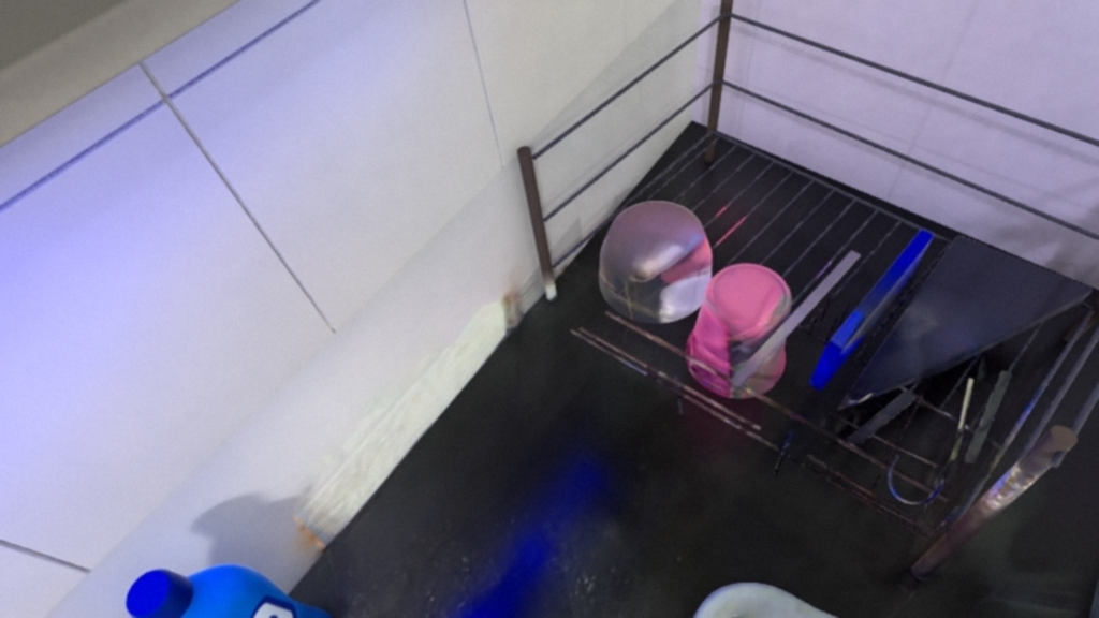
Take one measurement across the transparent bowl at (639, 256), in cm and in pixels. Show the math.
Actual span ≈ 11.8 cm
Edge pixels: (652, 324), (658, 200)
Apparent span = √((658 − 652)² + (324 − 200)²) = 124 px
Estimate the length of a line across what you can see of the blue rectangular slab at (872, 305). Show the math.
Actual span ≈ 17.0 cm
Edge pixels: (810, 384), (930, 232)
Apparent span = √((930 − 810)² + (384 − 232)²) = 194 px
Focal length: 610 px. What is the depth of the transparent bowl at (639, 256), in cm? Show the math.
Depth = focal length × actual span / apparent span = 610 × 11.8 / 124 = 58.0 cm
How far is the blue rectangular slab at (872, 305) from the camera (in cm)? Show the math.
Depth = focal length × actual span / apparent span = 610 × 17.0 / 194 = 53.5 cm
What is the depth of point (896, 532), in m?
0.512
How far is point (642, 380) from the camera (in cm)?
62.3
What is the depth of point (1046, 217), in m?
0.530
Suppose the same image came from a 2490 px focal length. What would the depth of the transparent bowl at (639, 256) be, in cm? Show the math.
Depth = focal length × actual span / apparent span = 2490 × 11.8 / 124 = 237.0 cm
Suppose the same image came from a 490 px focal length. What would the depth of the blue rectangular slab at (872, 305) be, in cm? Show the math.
Depth = focal length × actual span / apparent span = 490 × 17.0 / 194 = 42.9 cm
